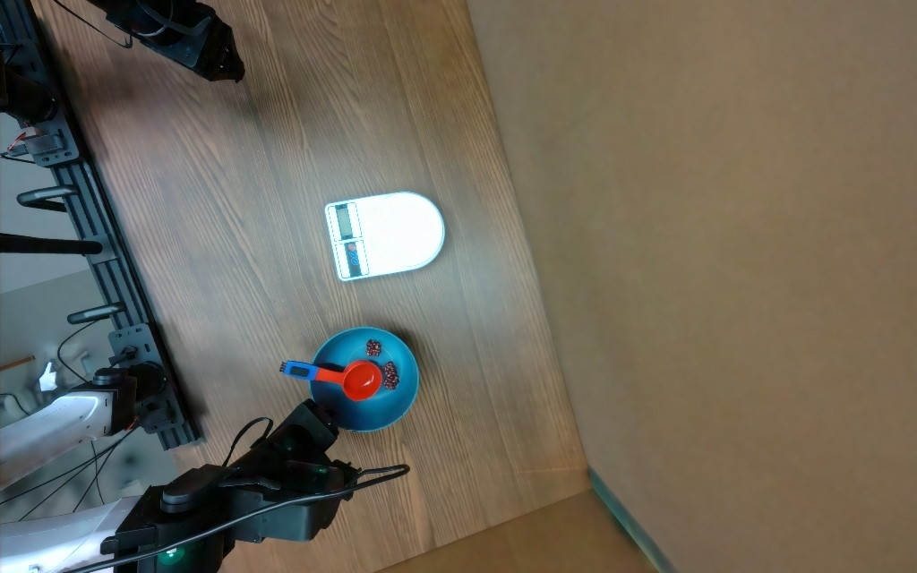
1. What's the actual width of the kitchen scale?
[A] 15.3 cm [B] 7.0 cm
[A] 15.3 cm
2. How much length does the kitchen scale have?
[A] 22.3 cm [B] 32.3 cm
[A] 22.3 cm
